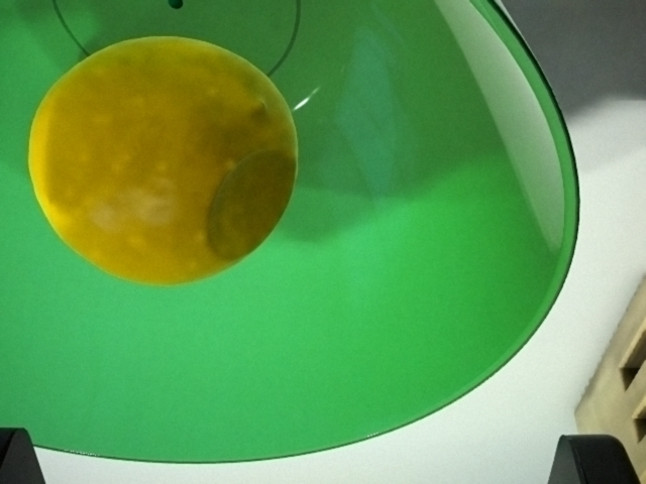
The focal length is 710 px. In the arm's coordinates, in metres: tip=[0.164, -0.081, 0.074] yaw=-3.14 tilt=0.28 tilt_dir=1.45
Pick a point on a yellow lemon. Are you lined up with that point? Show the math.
Yellow lemon: pixel (179, 179)
Going straight down, the gripper lands at: (323, 17)
Error right in the image: about -0.027 m
Error up in the image: about -0.009 m
Image right, in the arm's axes = (cos(yaw), sin(yaw)) = (cos(-3.14), sin(-3.14)) = (-1.000, -0.002)
Image up, in the arm's axes = (-sin(yaw), cos(yaw)) = (0.002, -1.000)
Move = error right * image right + error up * image up = -0.027 * (-1.000, -0.002) + (-0.009) * (0.002, -1.000) = (0.027, 0.009) m
New position = tip + move = (0.164, -0.081) + (0.027, 0.009) = (0.191, -0.072) m
Distance to move = sqrt(0.027^2 + 0.009^2) = 0.028 m
Lined up (within 0.02 m)? 0.028 >= 0.02, so no
